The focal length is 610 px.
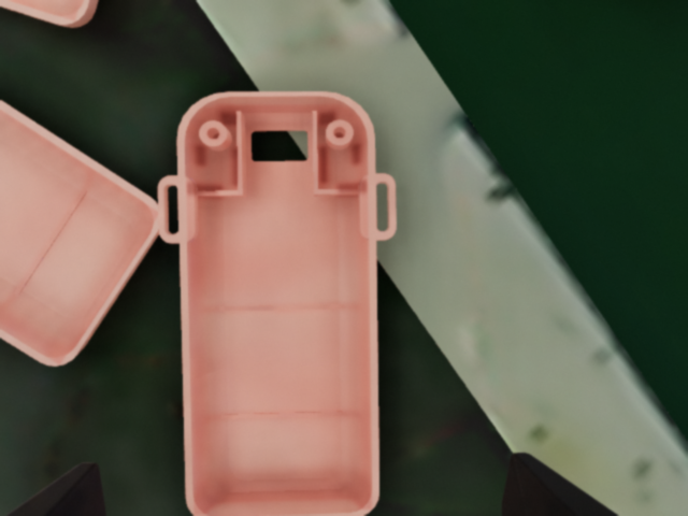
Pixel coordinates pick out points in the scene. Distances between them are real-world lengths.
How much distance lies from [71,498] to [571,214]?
0.426 ft

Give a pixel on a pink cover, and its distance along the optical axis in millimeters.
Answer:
(247, 249), 140 millimeters

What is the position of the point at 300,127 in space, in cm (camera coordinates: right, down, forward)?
(-1.0, -3.0, 13.9)

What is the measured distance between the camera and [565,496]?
0.089 meters

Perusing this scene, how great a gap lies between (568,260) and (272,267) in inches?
3.05

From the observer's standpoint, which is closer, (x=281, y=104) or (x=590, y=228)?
(x=281, y=104)

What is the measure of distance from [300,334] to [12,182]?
74mm

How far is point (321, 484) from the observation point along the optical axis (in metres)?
0.142

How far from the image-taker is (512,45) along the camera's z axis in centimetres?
15.7

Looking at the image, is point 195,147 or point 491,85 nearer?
point 195,147

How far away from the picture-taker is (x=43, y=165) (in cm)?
13.7

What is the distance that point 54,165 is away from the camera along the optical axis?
0.137 m

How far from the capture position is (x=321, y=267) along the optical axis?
0.140 m

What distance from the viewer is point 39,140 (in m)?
0.134

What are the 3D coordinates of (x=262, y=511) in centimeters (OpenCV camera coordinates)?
(-1.8, 5.6, 13.5)

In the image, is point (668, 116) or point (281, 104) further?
point (668, 116)

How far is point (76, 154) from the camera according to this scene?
0.129m
